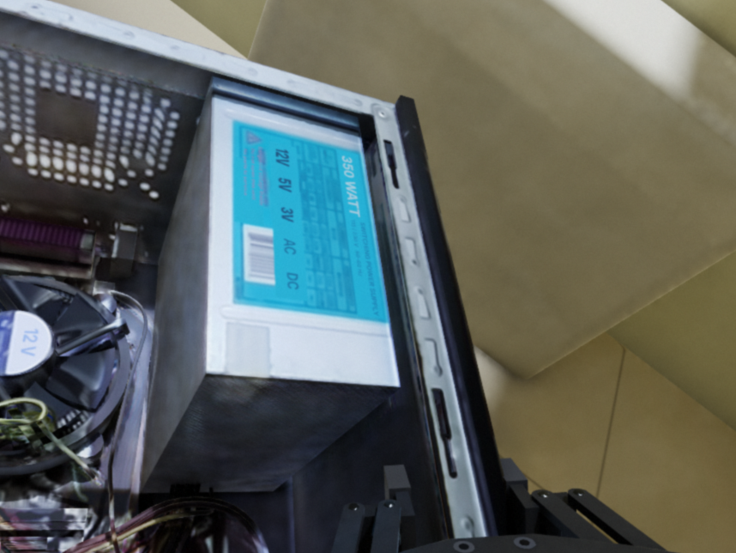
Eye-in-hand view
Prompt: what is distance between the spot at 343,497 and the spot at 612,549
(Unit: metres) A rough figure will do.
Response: 0.15 m

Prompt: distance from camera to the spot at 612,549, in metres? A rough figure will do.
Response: 0.14 m

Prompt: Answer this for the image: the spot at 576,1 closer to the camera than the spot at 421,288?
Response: Nope

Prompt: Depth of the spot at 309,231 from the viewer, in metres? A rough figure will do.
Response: 0.23 m

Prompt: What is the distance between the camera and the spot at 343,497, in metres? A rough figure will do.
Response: 0.27 m

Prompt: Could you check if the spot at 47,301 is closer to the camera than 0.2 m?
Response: Nope

